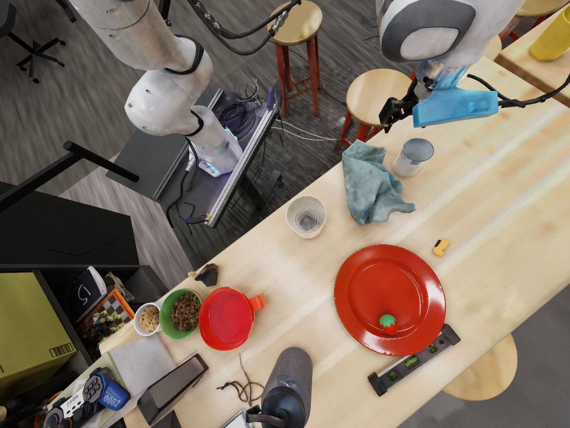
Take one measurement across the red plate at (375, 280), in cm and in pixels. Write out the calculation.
Actual span: about 25.8 cm
Edges: (353, 337), (426, 263)
Apparent span = sqrt((426 - 353)^2 + (337 - 263)^2) = 104 px
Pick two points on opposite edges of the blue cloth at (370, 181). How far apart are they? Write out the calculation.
Actual span: about 12.7 cm
Edges: (346, 194), (390, 172)
Apparent span = sqrt((390 - 346)^2 + (194 - 172)^2) = 49 px
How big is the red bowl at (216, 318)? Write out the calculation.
Actual span: about 14.5 cm
Edges: (210, 346), (241, 291)
Apparent span = sqrt((241 - 210)^2 + (346 - 291)^2) = 63 px
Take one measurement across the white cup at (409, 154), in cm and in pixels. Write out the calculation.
Actual span: about 7.2 cm
Edges: (402, 147), (421, 166)
Apparent span = sqrt((421 - 402)^2 + (166 - 147)^2) = 27 px
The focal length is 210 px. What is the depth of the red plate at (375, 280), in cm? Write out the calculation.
Depth = focal length * actual span / apparent span = 210 * 25.8 / 104 = 52.1 cm
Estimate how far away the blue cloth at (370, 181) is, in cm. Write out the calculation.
Depth = focal length * actual span / apparent span = 210 * 12.7 / 49 = 54.4 cm
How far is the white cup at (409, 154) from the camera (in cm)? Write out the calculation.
Depth = focal length * actual span / apparent span = 210 * 7.2 / 27 = 56.0 cm
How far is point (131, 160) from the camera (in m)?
0.907
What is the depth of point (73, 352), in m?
0.876
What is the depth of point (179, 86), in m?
0.490
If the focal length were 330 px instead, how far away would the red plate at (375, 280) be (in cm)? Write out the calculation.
Depth = focal length * actual span / apparent span = 330 * 25.8 / 104 = 81.9 cm
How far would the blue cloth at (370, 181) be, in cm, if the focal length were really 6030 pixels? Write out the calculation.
Depth = focal length * actual span / apparent span = 6030 * 12.7 / 49 = 1562.9 cm
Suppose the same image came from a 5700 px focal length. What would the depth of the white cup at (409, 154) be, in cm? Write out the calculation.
Depth = focal length * actual span / apparent span = 5700 * 7.2 / 27 = 1520.0 cm
